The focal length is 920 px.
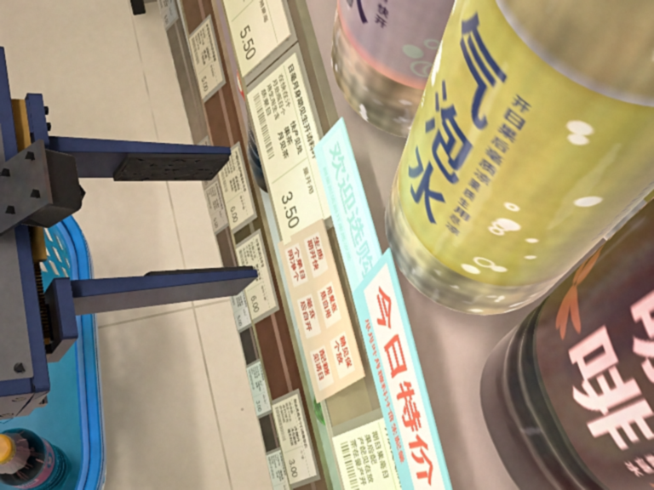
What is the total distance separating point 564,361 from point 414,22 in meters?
0.101

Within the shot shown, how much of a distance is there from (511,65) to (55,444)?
1092 mm

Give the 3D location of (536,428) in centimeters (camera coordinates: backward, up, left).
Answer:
(-24.3, -4.8, -5.5)

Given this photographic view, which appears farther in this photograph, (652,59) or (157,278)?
(157,278)

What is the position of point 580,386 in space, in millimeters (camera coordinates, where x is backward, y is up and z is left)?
(-203, -31, -56)

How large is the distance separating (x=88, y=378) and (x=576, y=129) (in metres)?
0.829

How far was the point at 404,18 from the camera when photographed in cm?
25.1

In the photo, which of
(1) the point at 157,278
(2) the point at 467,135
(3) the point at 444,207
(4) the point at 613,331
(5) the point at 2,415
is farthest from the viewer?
(1) the point at 157,278

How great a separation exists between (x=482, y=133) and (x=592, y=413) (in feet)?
0.217

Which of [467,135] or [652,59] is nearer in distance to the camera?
[652,59]

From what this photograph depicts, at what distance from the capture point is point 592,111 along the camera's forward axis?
0.165 metres

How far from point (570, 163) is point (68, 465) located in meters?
1.038

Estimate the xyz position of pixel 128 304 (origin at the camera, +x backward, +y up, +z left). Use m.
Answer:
(-0.410, -0.027, 0.088)

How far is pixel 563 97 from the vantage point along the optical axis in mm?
166

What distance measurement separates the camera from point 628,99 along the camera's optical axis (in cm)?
15.8

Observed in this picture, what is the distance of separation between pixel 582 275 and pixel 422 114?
58 mm

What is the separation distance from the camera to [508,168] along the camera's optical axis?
0.648 feet

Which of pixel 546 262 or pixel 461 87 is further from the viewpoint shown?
pixel 546 262

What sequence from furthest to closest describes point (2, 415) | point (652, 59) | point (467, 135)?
point (2, 415) > point (467, 135) > point (652, 59)

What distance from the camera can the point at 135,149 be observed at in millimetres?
419

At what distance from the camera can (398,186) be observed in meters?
0.268

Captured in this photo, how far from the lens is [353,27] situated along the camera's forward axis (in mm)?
276

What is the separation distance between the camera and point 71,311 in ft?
1.214
